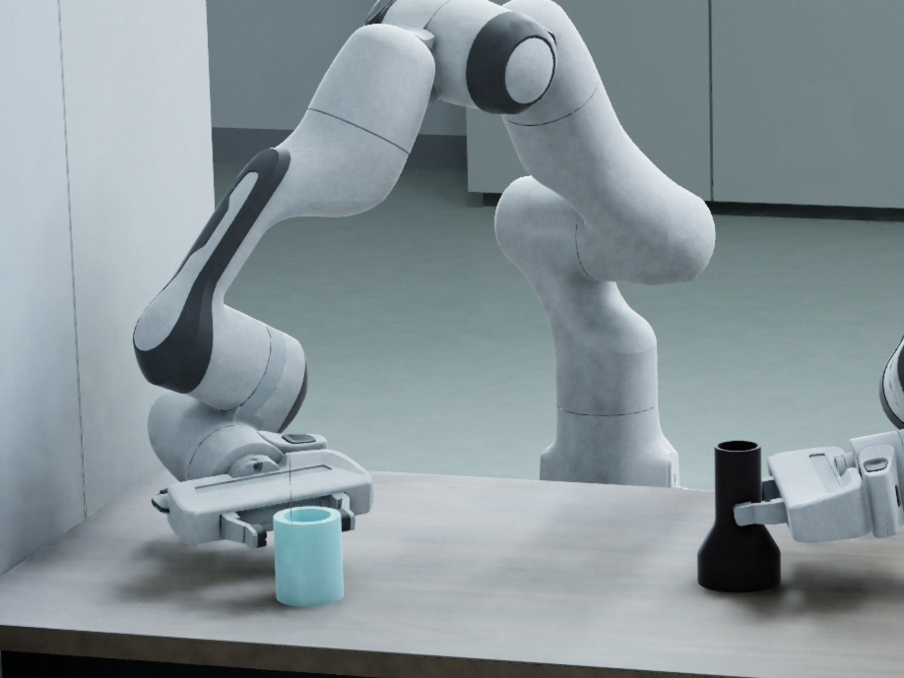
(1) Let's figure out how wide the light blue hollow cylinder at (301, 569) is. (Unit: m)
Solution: 0.06 m
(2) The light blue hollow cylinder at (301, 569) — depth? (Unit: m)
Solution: 3.63 m
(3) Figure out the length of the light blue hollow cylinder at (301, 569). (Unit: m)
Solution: 0.10 m
